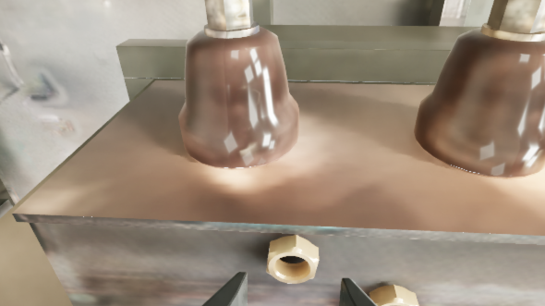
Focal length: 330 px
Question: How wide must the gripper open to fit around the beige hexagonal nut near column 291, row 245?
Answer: Best guess: 0.6 in.

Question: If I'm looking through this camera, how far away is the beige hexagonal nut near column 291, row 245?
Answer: Somewhere near 4.2 in.

